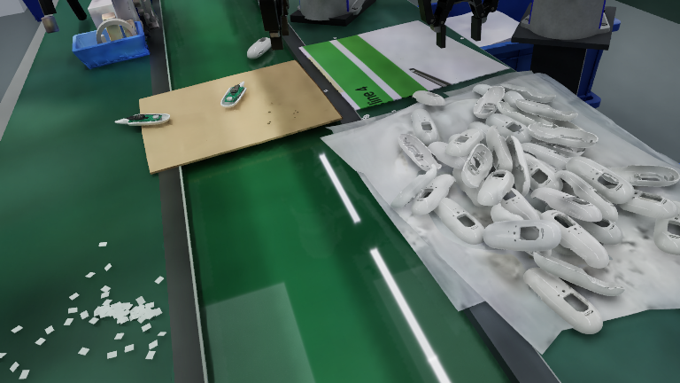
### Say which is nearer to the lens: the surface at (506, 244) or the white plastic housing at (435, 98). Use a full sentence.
The nearer to the camera, of the surface at (506, 244) and the white plastic housing at (435, 98), is the surface at (506, 244).

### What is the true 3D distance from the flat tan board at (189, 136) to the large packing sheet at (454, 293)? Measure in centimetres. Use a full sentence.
The direct distance between the flat tan board at (189, 136) and the large packing sheet at (454, 293) works out to 58.0 cm.

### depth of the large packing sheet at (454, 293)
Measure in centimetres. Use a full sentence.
Looking through the camera, the large packing sheet at (454, 293) is about 57.6 cm away.

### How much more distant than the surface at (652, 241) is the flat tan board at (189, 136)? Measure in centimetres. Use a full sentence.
The depth of the flat tan board at (189, 136) exceeds that of the surface at (652, 241) by 30.7 cm.

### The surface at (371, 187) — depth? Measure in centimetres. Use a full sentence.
The distance from the camera to the surface at (371, 187) is 74.6 cm.

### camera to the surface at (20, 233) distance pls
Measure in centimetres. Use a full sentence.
Along the camera's viewing axis, the surface at (20, 233) is 75.4 cm out.

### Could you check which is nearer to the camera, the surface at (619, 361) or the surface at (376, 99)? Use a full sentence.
Of the surface at (619, 361) and the surface at (376, 99), the one in front from the camera's view is the surface at (619, 361).

